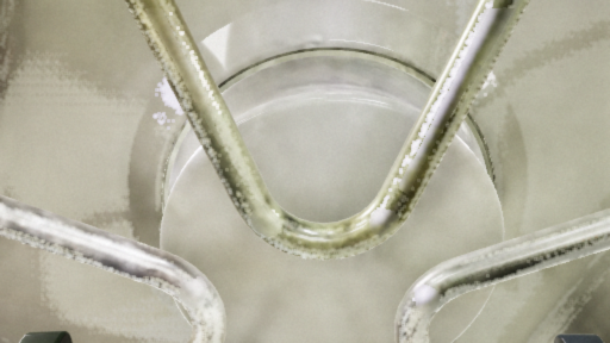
Operator: Roughly how far is pixel 124,136 from pixel 111,110 in the actual scene? Use a full sentence.
Robot: The actual distance between pixel 124,136 and pixel 111,110 is close to 0.8 cm.
Operator: Tell me which of pixel 53,126 and the grate @ 263,223 is more distant from the lens. Use a full sentence.
Robot: Of pixel 53,126 and the grate @ 263,223, the more remote from the camera is pixel 53,126.
Operator: Pixel 111,110 closer than pixel 448,164? True or false?
Robot: False.
Operator: In terms of distance to the camera, which is greater: pixel 450,262 or pixel 379,281? Use a full sentence.
Robot: Of the two, pixel 450,262 and pixel 379,281, the farther is pixel 379,281.
Operator: In this picture, how far from the camera is pixel 248,23? Use a full sentence.
Robot: From the viewpoint of this photo, pixel 248,23 is 12.7 cm away.
